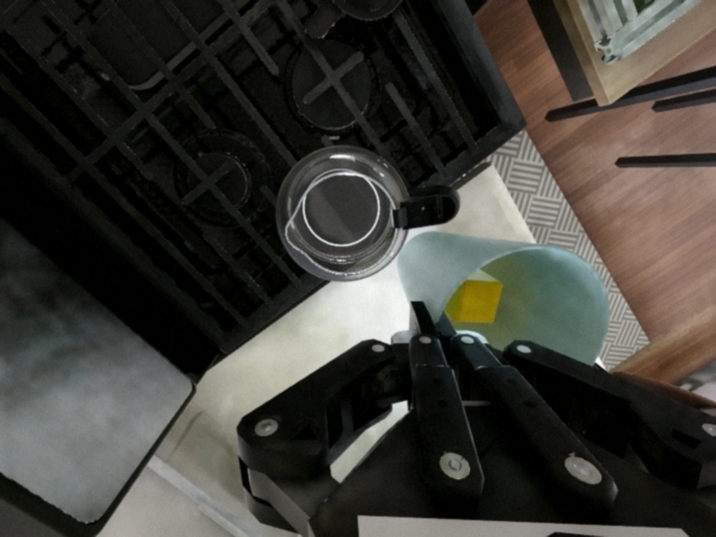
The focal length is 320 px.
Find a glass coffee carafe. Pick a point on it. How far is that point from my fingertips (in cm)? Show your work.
Where the fingertips would meet: at (423, 319), depth ≈ 16.8 cm
Glass coffee carafe: at (359, 192), depth ≈ 43.0 cm
Ahead = object depth - fingertip depth = 43.0 - 16.8 = 26.2 cm
Right of the fingertips ≈ -3.2 cm
Down from the fingertips ≈ -12.8 cm
Straight-line distance = √(ahead² + right² + down²) = √(26.2² + (-3.2)² + (-12.8)²) = 29.3 cm
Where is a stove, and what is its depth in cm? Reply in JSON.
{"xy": [178, 295], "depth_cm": 45.5}
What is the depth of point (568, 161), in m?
1.398
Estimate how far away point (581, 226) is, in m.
1.484
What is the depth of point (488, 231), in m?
0.502
